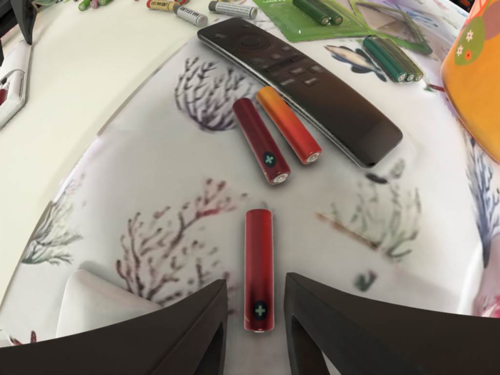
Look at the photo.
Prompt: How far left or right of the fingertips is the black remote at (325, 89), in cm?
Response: My estimate is 3.7 centimetres right.

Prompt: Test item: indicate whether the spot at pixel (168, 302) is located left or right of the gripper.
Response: Left, that's it.

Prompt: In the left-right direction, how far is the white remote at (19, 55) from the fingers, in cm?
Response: 26.9 centimetres left, more or less.

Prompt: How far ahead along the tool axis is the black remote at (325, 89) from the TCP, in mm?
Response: 53 millimetres forward.

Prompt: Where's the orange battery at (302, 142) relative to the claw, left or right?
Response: right

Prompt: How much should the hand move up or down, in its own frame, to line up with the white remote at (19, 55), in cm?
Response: Move 17.2 centimetres up.

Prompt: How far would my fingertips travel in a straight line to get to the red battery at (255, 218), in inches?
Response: 1.0 inches away.

